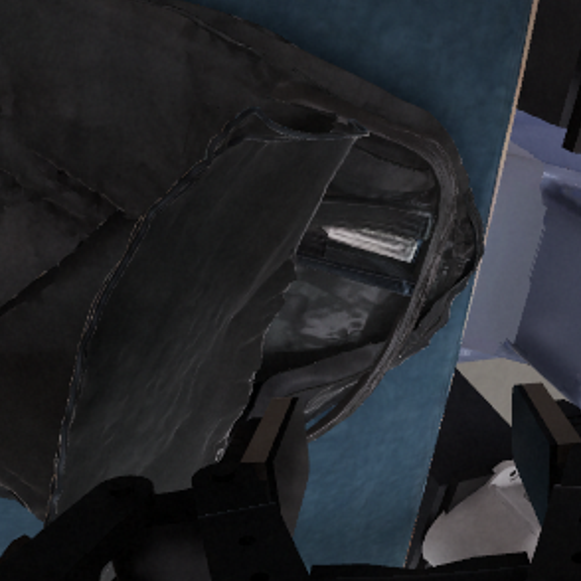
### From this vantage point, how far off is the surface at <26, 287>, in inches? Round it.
approx. 11 inches

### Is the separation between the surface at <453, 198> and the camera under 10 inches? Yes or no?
no

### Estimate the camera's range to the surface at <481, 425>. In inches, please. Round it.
approx. 27 inches

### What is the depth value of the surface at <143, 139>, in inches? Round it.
approx. 10 inches

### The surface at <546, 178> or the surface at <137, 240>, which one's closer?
the surface at <137, 240>

